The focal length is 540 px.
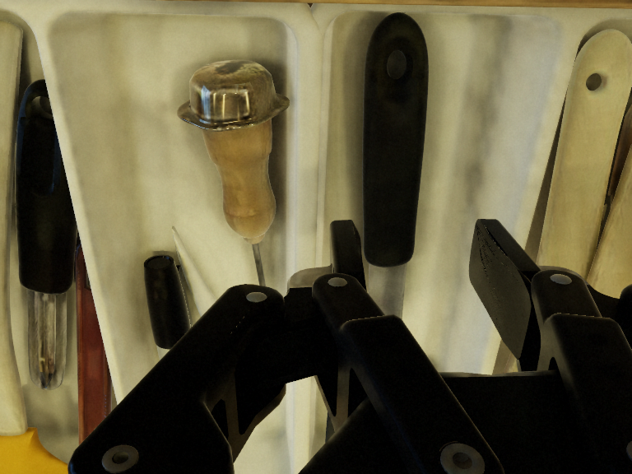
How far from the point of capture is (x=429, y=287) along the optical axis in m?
0.301

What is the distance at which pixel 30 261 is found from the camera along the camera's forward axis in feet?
0.877

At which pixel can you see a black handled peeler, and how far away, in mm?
[34, 169], 246 mm

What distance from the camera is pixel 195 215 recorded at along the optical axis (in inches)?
10.89

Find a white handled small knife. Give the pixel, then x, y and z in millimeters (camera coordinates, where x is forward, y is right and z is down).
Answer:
(199, 290), at (292, -64, 29)

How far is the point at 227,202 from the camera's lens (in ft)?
0.815

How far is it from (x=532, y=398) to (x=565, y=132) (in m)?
0.186

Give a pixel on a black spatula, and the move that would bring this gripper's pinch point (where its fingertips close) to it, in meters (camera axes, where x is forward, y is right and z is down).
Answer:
[401, 146], offset (0.065, 0.008, -0.044)

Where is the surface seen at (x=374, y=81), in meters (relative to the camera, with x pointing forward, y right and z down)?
(0.223, 0.025, -0.065)

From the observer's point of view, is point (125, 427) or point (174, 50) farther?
point (174, 50)

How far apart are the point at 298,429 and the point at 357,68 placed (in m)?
0.191

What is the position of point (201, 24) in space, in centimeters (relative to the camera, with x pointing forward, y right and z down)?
(23.1, -4.9, -9.2)

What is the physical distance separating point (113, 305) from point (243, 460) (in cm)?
14.4

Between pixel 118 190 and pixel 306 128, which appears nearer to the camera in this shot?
pixel 306 128

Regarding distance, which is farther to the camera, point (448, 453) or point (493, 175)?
point (493, 175)

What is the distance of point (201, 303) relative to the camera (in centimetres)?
29.6

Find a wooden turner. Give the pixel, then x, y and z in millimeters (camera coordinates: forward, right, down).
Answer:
[582,130], at (243, 121, -48)

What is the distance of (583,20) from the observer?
19.1 cm

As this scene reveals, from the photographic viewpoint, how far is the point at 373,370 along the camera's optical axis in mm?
89

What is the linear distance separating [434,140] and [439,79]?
29 millimetres

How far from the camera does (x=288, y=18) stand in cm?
18.9
